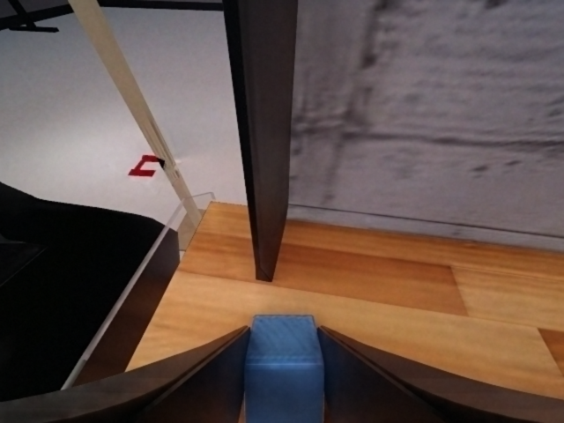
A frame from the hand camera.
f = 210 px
So how far away from us is the surface at 440,319 in this picture in inches? 4.2 inches
Could you estimate how far the surface at 452,309 is from the camera in inches? 4.3 inches
Let me know the depth of the surface at 290,337. Use inches. 3.4 inches
Is the surface at 121,248 in front of the surface at 432,271, as seen from the camera? no
Depth of the surface at 252,379 from the viewer in inches? 2.9 inches
